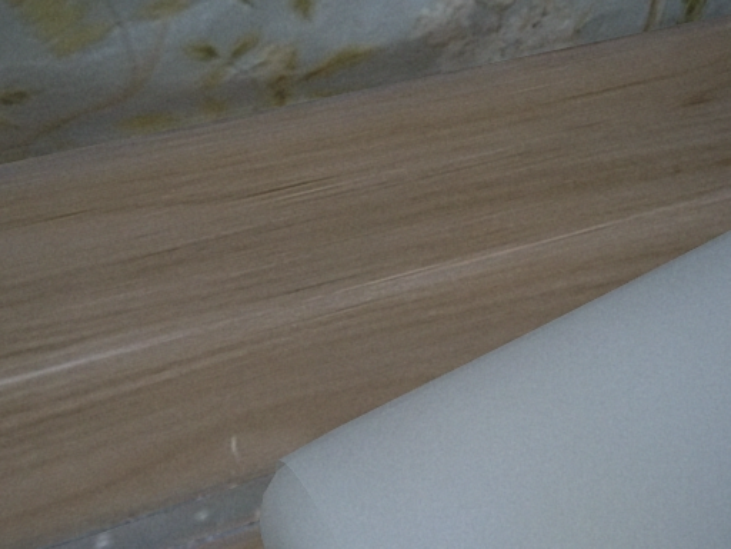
<question>Calculate the distance from the surface at (260, 473) to the surface at (59, 52). [centimetres]</question>
<answer>~24.5 centimeters</answer>
<question>Calculate the distance from the surface at (267, 268) to the surface at (667, 46). [centimetres]</question>
<answer>~33.3 centimeters</answer>
<question>Calculate the distance from the surface at (283, 133) to the surface at (588, 190). [centimetres]</question>
<answer>~18.1 centimeters</answer>
<question>Range to the surface at (267, 268)? [centimetres]</question>
<answer>~44.1 centimeters</answer>
<question>please estimate depth for the surface at (631, 16)
[centimetres]</question>
<answer>~60.3 centimeters</answer>
<question>Depth reading at the surface at (588, 190)? [centimetres]</question>
<answer>~48.3 centimeters</answer>
